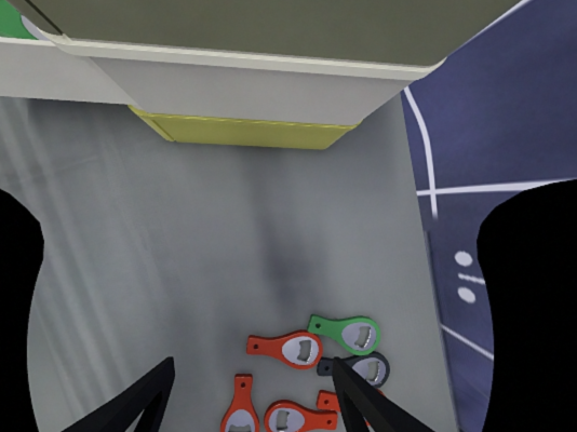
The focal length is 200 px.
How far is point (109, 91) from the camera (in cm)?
13.8
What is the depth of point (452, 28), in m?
0.080
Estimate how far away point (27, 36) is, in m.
0.140
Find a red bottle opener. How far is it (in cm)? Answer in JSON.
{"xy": [240, 407], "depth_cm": 24.8}
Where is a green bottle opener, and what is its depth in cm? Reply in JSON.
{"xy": [334, 328], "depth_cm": 24.9}
